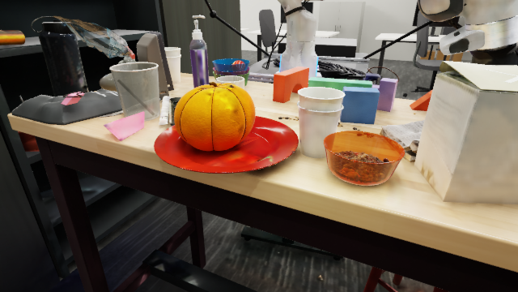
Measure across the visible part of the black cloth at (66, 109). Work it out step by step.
True span ≈ 6.4 cm
Edge pixels: (65, 94), (68, 123)
Span in the image = √((68 - 65)² + (123 - 94)²) = 29 px
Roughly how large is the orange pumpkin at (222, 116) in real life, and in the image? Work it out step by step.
True span ≈ 13.8 cm
Edge pixels: (174, 116), (255, 116)
Span in the image = 255 - 174 = 81 px
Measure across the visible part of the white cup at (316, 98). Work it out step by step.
True span ≈ 6.9 cm
Edge pixels: (299, 98), (342, 98)
Span in the image = 342 - 299 = 43 px
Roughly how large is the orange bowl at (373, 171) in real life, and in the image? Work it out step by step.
True span ≈ 11.1 cm
Edge pixels: (326, 158), (402, 158)
Span in the image = 402 - 326 = 76 px
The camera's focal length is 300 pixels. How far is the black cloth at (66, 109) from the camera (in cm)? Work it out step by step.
Depth = focal length · true span / span in the image = 300 · 6.4 / 29 = 66.2 cm
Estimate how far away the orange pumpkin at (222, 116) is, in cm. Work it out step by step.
Depth = focal length · true span / span in the image = 300 · 13.8 / 81 = 51.1 cm
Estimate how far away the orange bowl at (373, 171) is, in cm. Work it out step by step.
Depth = focal length · true span / span in the image = 300 · 11.1 / 76 = 43.8 cm
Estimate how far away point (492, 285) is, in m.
0.39
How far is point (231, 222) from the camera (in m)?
1.87
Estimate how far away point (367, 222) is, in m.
0.42
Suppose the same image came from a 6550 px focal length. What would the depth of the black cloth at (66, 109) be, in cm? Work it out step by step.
Depth = focal length · true span / span in the image = 6550 · 6.4 / 29 = 1445.5 cm
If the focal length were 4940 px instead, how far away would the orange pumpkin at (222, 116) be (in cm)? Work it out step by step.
Depth = focal length · true span / span in the image = 4940 · 13.8 / 81 = 841.6 cm
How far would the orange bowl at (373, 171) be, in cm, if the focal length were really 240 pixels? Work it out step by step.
Depth = focal length · true span / span in the image = 240 · 11.1 / 76 = 35.1 cm
